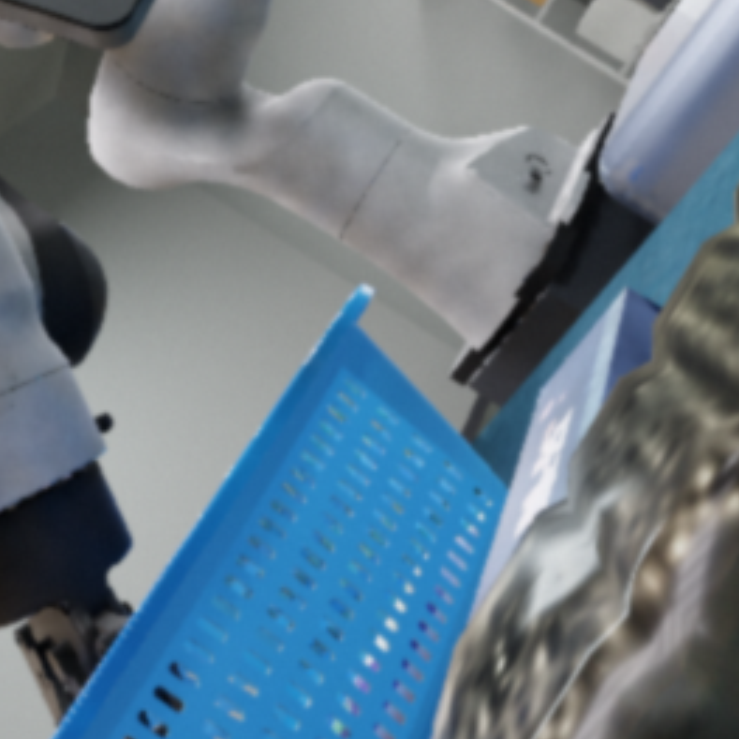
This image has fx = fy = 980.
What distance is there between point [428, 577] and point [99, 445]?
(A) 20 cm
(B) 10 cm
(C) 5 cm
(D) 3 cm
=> A
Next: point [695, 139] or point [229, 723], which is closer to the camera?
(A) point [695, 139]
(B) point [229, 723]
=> B
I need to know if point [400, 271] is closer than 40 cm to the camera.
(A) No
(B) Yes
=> A
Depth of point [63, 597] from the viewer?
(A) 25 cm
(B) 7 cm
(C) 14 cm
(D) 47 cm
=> D
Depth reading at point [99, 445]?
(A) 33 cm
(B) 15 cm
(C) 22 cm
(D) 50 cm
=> D
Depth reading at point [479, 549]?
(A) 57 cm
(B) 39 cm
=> B
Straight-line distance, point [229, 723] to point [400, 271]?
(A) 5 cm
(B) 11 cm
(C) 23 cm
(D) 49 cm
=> D
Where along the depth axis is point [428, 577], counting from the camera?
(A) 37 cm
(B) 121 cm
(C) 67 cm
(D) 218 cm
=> A
